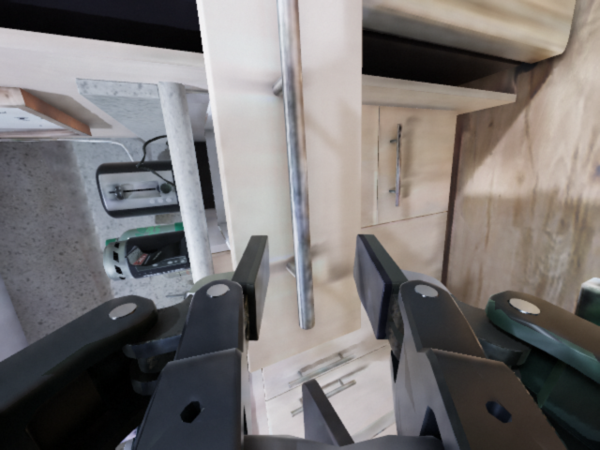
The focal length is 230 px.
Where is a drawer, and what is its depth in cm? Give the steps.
Location: (416, 151)
Edge pixels: (414, 217), (418, 108)
Apparent span = √((418 - 414)² + (217 - 108)²) = 109 px
Actual span ≈ 29.6 cm
Depth = focal length × actual span / apparent span = 230 × 29.6 / 109 = 62.5 cm
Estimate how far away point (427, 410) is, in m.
0.04
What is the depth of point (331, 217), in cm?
19.4
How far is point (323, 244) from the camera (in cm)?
19.6
